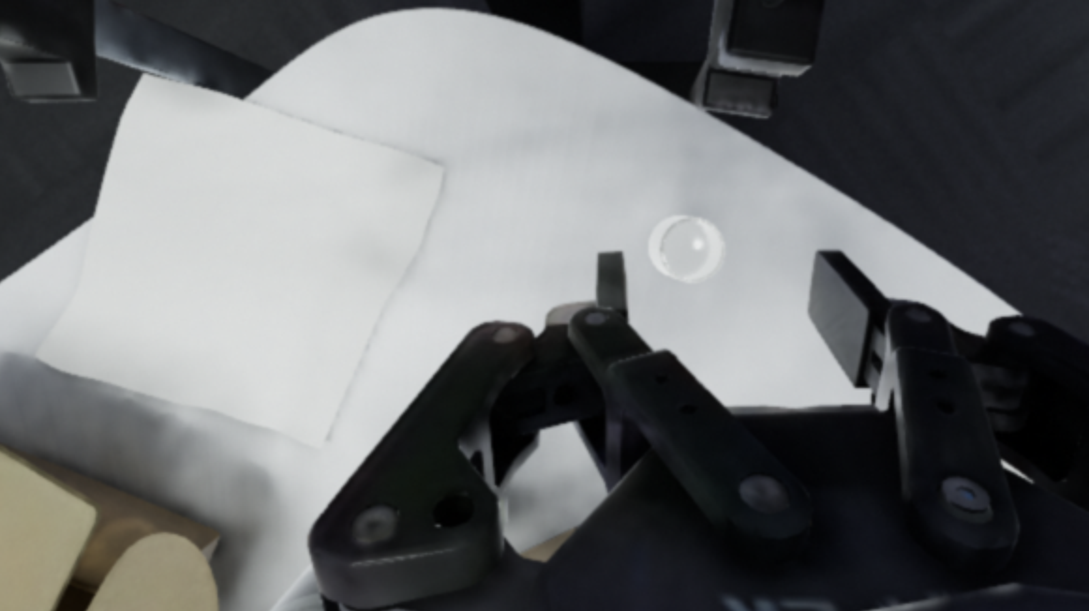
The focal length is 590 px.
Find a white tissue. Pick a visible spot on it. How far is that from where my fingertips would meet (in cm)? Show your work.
Where the fingertips would meet: pixel (714, 274), depth ≈ 17.4 cm
White tissue: pixel (220, 244), depth ≈ 22.5 cm
Ahead = object depth - fingertip depth = 22.5 - 17.4 = 5.1 cm
Right of the fingertips ≈ -18.0 cm
Down from the fingertips ≈ -0.9 cm
Total distance = √(ahead² + right² + down²) = √(5.1² + (-18.0)² + (-0.9)²) = 18.7 cm
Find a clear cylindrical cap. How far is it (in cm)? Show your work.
Location: (688, 261)
Opposite edges: (686, 217), (686, 282)
Apparent size = 282 - 217 = 65 px
Physical size ≈ 2.1 cm
Distance from the camera = focal length · physical size / apparent size = 590 · 2.1 / 65 = 19.1 cm
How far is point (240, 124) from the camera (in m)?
0.224
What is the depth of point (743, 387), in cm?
23.3
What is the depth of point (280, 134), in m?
0.224
